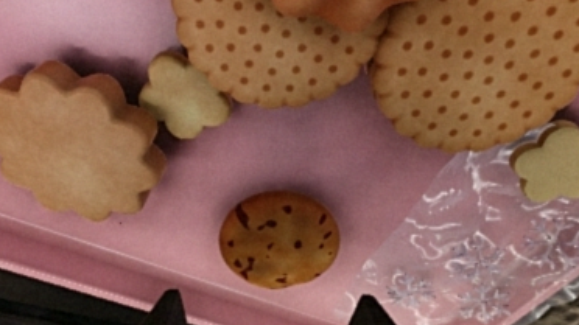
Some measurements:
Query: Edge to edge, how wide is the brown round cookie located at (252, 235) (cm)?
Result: Roughly 3 centimeters
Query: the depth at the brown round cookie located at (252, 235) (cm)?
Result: Roughly 11 centimeters
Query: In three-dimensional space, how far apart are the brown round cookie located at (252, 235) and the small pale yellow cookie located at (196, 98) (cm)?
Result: Roughly 4 centimeters
